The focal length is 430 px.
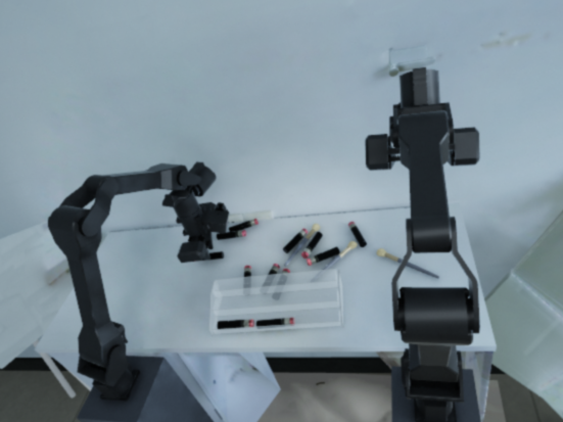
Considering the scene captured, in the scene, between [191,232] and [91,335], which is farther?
[191,232]

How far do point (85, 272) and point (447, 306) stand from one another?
619 millimetres

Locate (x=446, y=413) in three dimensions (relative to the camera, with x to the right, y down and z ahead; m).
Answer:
(0.258, 0.316, 0.661)

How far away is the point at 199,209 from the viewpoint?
101.4 cm

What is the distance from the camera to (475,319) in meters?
0.415

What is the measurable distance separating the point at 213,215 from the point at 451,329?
70.8 cm

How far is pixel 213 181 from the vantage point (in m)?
1.047

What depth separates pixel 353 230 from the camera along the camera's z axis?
1054 millimetres

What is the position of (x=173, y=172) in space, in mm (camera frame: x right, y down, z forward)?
(-231, -83, 916)

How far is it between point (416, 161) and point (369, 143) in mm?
242

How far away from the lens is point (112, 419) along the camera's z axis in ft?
2.772

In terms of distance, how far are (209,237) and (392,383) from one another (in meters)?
0.568

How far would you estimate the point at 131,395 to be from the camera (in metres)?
0.875

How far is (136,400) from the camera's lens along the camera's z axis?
86.5cm

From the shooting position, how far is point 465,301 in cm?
41.4

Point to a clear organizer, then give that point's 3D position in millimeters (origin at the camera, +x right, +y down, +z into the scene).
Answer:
[239, 303], at (-94, 209, 961)

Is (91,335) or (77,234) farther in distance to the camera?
(91,335)

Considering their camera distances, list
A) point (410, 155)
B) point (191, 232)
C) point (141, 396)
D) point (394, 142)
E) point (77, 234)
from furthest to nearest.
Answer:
point (191, 232) → point (141, 396) → point (77, 234) → point (394, 142) → point (410, 155)

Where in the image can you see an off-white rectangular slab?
[244, 217]
